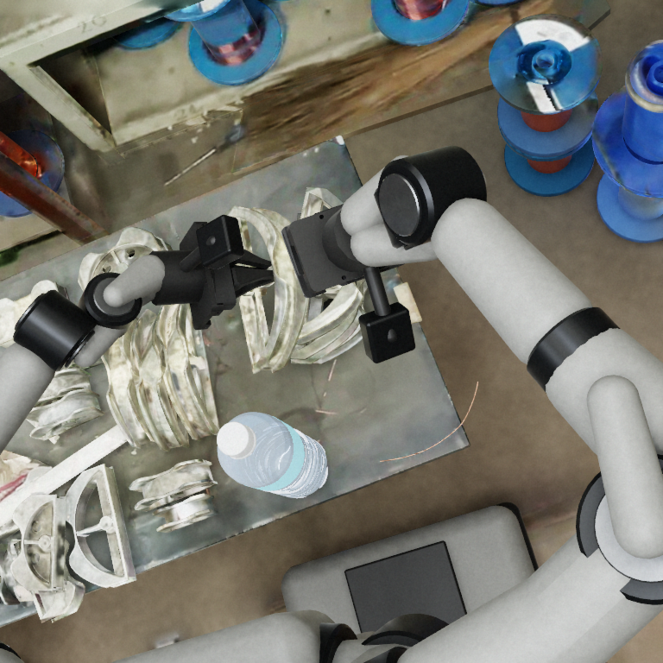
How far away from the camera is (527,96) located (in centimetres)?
179.7

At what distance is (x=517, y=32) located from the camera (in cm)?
183.1

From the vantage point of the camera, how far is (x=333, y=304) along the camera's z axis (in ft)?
3.833

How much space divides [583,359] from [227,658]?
364mm

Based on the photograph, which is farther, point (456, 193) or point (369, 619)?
point (369, 619)

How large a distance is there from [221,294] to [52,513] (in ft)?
1.260

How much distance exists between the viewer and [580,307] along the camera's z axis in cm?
65.4

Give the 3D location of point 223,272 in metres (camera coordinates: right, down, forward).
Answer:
(-0.113, -0.062, 1.050)

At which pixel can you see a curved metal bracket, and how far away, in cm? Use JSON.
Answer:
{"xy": [193, 378], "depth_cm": 121.4}

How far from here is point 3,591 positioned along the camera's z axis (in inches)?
48.54

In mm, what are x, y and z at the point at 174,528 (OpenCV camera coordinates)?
(-193, 243, 1238)

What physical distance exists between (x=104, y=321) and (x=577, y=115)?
1276 mm

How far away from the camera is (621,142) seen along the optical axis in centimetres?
181.4

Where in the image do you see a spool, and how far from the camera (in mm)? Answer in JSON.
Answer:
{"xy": [541, 110], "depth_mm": 1785}

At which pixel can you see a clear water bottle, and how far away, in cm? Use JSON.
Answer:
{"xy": [286, 450], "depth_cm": 102.9}

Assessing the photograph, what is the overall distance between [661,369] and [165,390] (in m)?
0.723

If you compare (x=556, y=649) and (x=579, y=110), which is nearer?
(x=556, y=649)

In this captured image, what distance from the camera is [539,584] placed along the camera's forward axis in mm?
619

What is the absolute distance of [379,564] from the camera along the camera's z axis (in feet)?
6.163

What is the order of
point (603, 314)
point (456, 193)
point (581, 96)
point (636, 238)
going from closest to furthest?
1. point (603, 314)
2. point (456, 193)
3. point (581, 96)
4. point (636, 238)
